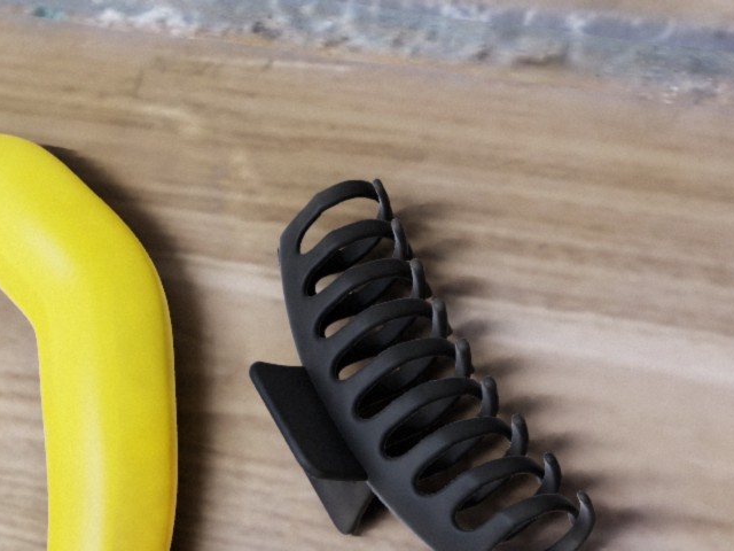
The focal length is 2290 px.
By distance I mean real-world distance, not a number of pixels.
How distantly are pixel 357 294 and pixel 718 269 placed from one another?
92 mm

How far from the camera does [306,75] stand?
0.621 meters

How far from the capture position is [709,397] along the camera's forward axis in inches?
21.66

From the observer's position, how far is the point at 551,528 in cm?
55.1

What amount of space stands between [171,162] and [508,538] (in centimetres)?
15.1

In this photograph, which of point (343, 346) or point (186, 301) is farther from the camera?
point (186, 301)

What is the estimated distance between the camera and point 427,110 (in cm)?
60.5

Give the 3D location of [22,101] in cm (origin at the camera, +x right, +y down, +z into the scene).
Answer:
(-9.8, -4.9, 64.9)

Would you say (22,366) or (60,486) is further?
(22,366)

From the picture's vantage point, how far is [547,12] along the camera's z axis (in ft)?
1.981

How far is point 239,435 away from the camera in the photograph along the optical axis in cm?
58.8

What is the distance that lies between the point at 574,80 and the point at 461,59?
0.106 feet

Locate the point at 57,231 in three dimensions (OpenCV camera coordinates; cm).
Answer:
(-8.0, -1.1, 59.0)

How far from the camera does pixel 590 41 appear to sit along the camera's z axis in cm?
59.6

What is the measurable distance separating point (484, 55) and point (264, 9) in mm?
68

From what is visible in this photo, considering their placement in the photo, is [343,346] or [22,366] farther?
[22,366]

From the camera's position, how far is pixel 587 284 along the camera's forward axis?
0.571m
